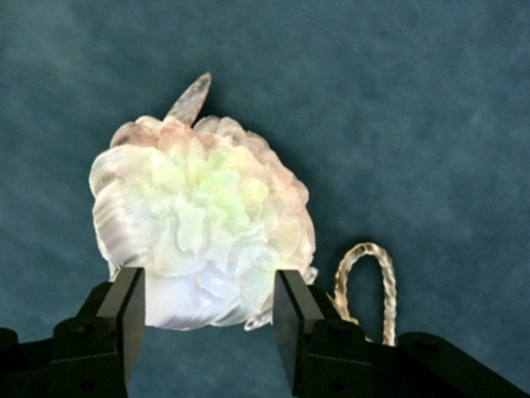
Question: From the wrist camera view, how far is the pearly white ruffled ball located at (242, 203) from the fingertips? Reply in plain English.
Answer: Around 6.7 centimeters to the pearly white ruffled ball located at (242, 203).

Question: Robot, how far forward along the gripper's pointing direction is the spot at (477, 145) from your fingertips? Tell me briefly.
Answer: Roughly 13.3 centimeters ahead of the tips.

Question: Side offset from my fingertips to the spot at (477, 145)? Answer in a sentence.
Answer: I'd say 15.6 centimeters right.

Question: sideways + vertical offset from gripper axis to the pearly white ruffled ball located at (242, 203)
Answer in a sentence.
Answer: The alignment correction needed for the pearly white ruffled ball located at (242, 203) in the gripper's own frame is 1.5 centimeters right and 1.7 centimeters up.

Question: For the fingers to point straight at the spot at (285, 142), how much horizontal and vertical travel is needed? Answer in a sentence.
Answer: You'd go 4.4 centimeters right and 3.5 centimeters up.

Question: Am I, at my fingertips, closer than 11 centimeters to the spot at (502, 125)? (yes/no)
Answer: No.

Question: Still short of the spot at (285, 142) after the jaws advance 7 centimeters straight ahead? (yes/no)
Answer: Yes.

